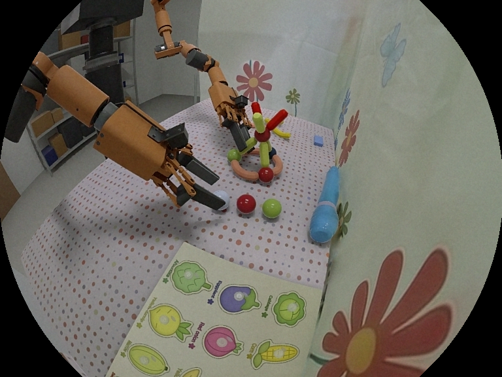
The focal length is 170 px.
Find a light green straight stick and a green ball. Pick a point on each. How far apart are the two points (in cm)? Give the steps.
Light green straight stick: pixel (259, 123), depth: about 29.4 cm
Green ball: pixel (274, 209), depth: about 28.8 cm
Gap in the image plane: about 15.3 cm
Depth gap = 29.4 - 28.8 = 0.6 cm
Distance = sqrt(gap in the image plane^2 + depth gap^2) = sqrt(15.3^2 + 0.6^2) = 15.3 cm
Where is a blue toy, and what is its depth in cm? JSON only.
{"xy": [319, 224], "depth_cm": 26.4}
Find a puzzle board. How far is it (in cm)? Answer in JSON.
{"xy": [228, 273], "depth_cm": 22.1}
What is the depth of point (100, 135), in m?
0.124
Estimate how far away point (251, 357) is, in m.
0.141
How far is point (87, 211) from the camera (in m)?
0.244
